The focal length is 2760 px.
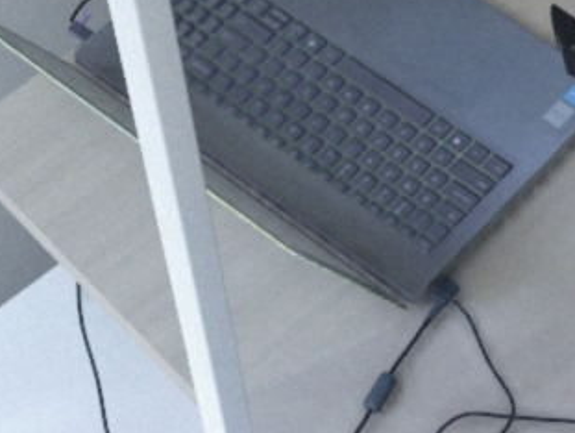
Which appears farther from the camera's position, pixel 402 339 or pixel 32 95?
pixel 32 95

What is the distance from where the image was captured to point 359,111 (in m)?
2.182

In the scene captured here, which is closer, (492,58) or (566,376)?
(566,376)

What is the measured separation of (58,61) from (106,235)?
0.141m

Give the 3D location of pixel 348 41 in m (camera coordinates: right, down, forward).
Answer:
(0.049, -0.141, 2.219)

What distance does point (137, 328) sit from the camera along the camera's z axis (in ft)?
6.938

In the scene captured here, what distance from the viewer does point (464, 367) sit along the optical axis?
2.075 meters

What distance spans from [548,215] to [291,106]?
223 mm

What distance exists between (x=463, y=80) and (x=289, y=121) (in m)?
0.142

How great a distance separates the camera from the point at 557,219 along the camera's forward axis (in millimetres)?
2137

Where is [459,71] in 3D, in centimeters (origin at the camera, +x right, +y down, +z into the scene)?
(13.7, -11.6, 219.7)

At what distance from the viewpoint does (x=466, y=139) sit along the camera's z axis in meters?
2.161

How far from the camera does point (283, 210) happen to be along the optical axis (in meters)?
2.145

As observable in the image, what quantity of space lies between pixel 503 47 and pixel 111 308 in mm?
379

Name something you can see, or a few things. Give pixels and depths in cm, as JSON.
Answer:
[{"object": "dark gray laptop", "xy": [418, 71], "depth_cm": 219.9}, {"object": "black cable", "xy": [372, 400], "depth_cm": 205.0}]

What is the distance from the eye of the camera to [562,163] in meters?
2.163

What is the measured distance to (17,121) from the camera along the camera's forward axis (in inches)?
87.54
